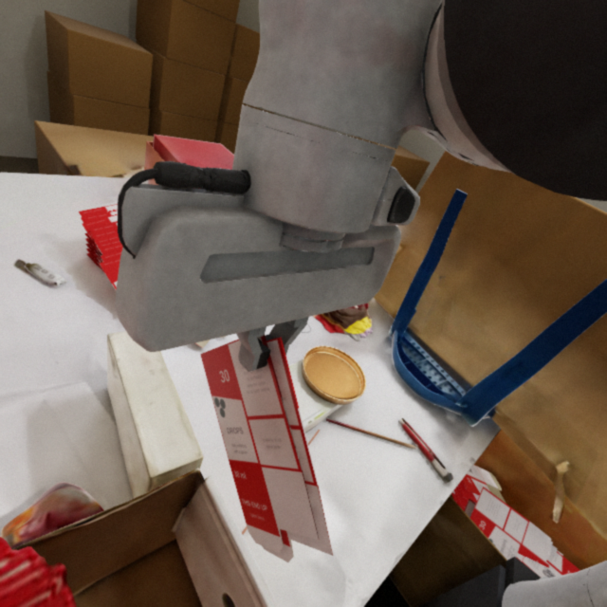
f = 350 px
the round tan lid @ (341, 369) width estimate ... 14.5 cm
direct distance the round tan lid @ (341, 369)–the blue plastic basket @ (424, 381) ... 24.1 cm
camera-nearest of the flat box @ (271, 503) and the blue plastic basket @ (424, 381) ... the flat box
